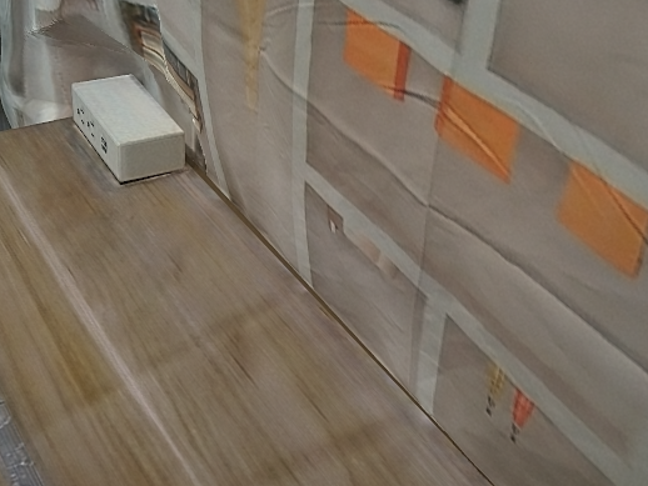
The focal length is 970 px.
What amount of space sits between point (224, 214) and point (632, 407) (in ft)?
1.623

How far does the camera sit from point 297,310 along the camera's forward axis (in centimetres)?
81.0

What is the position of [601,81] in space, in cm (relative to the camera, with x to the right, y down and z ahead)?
(13.3, -7.7, 46.4)

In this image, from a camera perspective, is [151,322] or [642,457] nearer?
[642,457]

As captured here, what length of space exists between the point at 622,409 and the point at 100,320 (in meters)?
0.434

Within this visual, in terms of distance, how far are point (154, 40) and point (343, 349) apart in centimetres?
41.3

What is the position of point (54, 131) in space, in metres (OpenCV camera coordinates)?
(-0.285, -0.118, 1.024)

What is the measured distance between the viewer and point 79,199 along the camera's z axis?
3.033 ft

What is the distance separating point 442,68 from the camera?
1.826 feet

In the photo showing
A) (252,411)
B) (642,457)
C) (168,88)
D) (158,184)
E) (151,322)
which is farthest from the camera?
(168,88)

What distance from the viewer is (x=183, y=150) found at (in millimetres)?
961

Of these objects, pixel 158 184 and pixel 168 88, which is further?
pixel 168 88

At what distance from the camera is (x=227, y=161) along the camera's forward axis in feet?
2.939

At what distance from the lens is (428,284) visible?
2.121ft

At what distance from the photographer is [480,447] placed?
0.653m

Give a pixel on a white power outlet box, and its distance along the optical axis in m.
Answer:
(109, 110), 0.972 m

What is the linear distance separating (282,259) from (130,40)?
31.4 centimetres

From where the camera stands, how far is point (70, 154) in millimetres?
989
